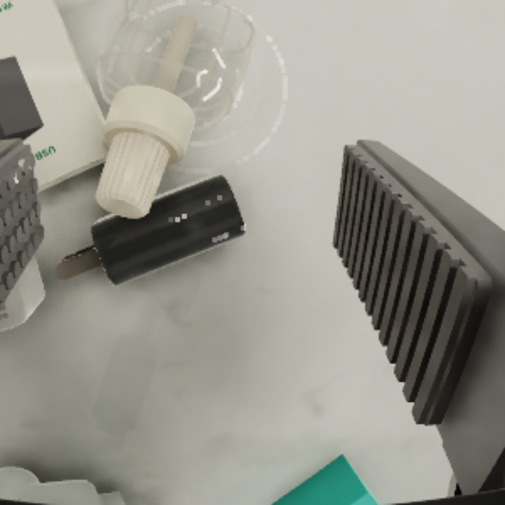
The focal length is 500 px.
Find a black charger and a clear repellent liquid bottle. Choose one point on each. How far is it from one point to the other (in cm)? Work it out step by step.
Black charger: at (182, 211), depth ~ 13.9 cm
Clear repellent liquid bottle: at (209, 51), depth ~ 13.2 cm
Gap across the image ~ 4.7 cm
Depth gap = 13.9 - 13.2 = 0.7 cm
Straight-line distance = sqrt(gap across the image**2 + depth gap**2) = sqrt(4.7**2 + 0.7**2) = 4.8 cm
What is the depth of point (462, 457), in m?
0.05
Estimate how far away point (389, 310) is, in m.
0.07
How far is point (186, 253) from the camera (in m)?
0.14
